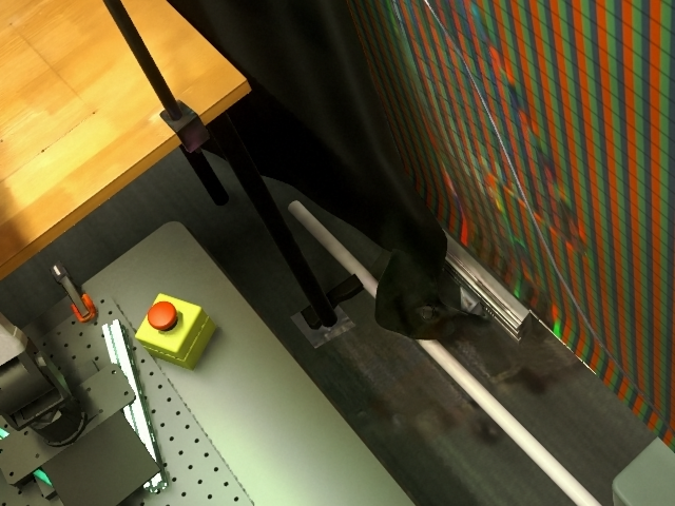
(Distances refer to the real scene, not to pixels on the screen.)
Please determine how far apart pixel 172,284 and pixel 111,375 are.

17 cm

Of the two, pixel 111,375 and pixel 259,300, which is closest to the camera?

pixel 111,375

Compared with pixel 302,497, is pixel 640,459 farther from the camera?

yep

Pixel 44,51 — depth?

183 cm

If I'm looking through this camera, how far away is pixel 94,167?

167 cm

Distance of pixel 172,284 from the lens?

153 cm

